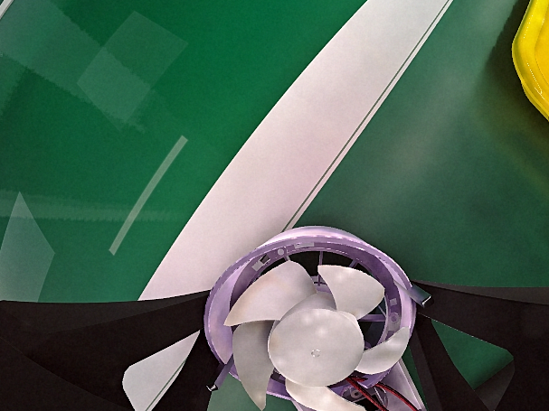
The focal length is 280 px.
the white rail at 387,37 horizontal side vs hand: Right
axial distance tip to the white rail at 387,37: 50 millimeters
